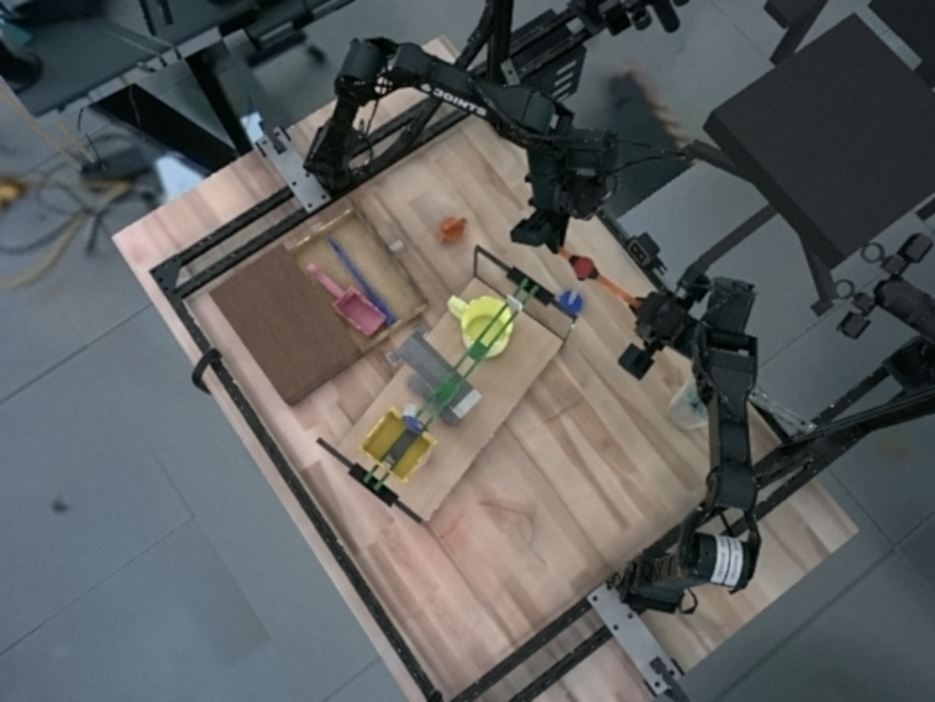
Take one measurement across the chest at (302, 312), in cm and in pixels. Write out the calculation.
True size ≈ 33.1 cm
Endpoints: (248, 350), (401, 243)
Apparent size = √((401 − 248)² + (350 − 243)²) = 187 px
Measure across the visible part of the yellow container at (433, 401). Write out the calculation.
True size ≈ 41.6 cm
Endpoints: (366, 488), (530, 277)
Apparent size = √((530 − 366)² + (488 − 277)²) = 267 px
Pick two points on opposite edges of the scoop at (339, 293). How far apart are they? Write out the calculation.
True size ≈ 16.4 cm
Endpoints: (308, 266), (376, 327)
Apparent size = √((376 − 308)² + (327 − 266)²) = 91 px
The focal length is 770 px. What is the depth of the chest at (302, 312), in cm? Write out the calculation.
Distance = focal length × true size / apparent size = 770 × 33.1 / 187 = 136.3 cm
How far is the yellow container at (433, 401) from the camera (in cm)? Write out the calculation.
Distance = focal length × true size / apparent size = 770 × 41.6 / 267 = 120.0 cm
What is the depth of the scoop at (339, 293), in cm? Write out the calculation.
Distance = focal length × true size / apparent size = 770 × 16.4 / 91 = 138.8 cm
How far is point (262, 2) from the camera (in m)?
1.478
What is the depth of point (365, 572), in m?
1.295
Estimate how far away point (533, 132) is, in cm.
105.2
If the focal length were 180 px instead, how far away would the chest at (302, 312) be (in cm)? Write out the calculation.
Distance = focal length × true size / apparent size = 180 × 33.1 / 187 = 31.9 cm
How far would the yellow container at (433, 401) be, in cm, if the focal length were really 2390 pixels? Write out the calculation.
Distance = focal length × true size / apparent size = 2390 × 41.6 / 267 = 372.4 cm
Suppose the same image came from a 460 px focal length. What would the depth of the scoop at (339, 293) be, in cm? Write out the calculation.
Distance = focal length × true size / apparent size = 460 × 16.4 / 91 = 82.9 cm
